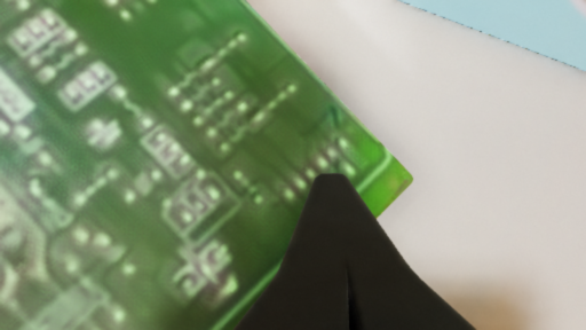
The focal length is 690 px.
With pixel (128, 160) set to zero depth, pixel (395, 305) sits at -49 millimeters.
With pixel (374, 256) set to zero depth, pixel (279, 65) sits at 48 millimeters.
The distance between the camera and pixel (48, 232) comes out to 114 millimeters.
